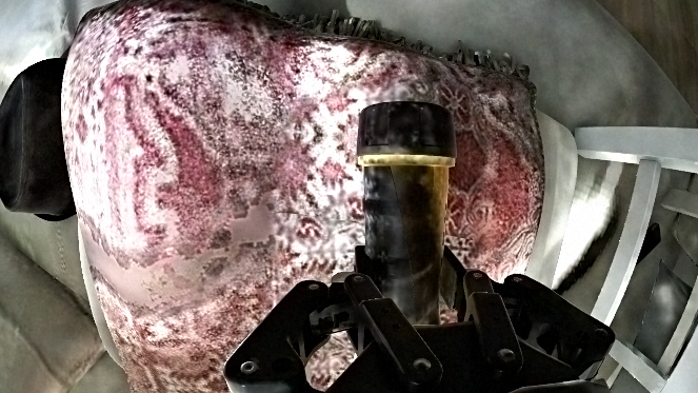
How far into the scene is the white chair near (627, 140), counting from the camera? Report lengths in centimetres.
19.5 centimeters

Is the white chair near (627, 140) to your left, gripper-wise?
No

